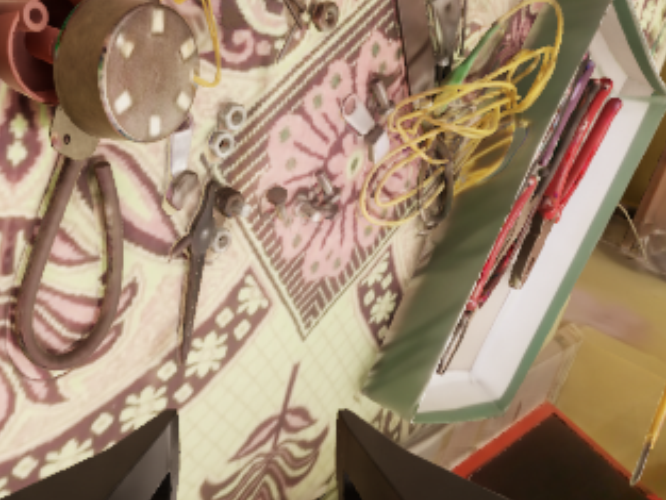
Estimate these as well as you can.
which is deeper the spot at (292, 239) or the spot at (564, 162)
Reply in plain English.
The spot at (564, 162).
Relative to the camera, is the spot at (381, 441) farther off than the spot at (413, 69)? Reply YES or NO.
NO
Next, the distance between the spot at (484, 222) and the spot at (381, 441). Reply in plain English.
About 396 mm apart.
